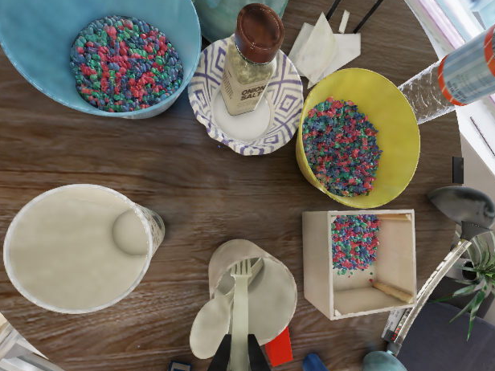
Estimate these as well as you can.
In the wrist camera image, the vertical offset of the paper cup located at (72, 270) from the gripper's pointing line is 0.017 m up.
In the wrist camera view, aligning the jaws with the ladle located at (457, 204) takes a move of 0.326 m right and 0.044 m up.
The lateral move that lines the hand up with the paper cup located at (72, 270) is 0.143 m left.
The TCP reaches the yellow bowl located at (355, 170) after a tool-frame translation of 0.169 m right, 0.094 m up and 0.185 m forward.
